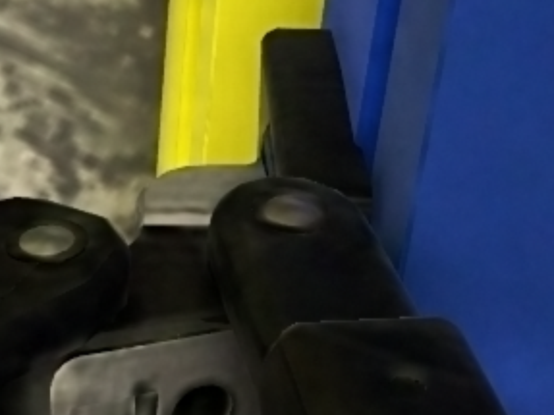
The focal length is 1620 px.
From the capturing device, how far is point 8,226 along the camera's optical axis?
11.8cm

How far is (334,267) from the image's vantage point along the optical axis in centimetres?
11.6

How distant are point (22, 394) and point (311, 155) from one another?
35 mm

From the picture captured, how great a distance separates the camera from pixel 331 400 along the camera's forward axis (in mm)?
94

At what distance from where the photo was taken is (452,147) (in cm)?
11.8

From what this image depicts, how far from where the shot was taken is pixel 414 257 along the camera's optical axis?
0.400 feet

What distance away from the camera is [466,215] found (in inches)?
4.74

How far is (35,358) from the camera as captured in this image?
111mm

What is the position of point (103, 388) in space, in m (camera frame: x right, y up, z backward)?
(-0.013, -0.013, -0.117)

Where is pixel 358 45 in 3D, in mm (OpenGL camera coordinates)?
(7, 14, -144)

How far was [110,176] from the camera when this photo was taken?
26.3 cm

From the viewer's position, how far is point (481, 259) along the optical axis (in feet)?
0.40

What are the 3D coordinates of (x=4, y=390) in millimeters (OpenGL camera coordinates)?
(-20, -14, -118)
